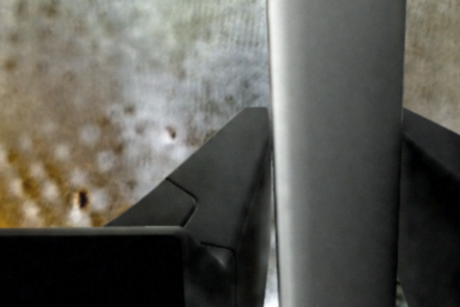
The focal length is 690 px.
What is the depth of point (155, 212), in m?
0.069
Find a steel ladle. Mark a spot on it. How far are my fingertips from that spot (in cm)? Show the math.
Where the fingertips would meet: pixel (310, 138), depth ≈ 11.3 cm
Steel ladle: pixel (319, 213), depth ≈ 9.1 cm
Ahead = object depth - fingertip depth = 9.1 - 11.3 = -2.2 cm
Right of the fingertips ≈ -0.1 cm
Down from the fingertips ≈ 0.9 cm
Straight-line distance = sqrt(ahead^2 + right^2 + down^2) = sqrt((-2.2)^2 + (-0.1)^2 + 0.9^2) = 2.4 cm
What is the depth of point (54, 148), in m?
0.321
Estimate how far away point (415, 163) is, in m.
0.088
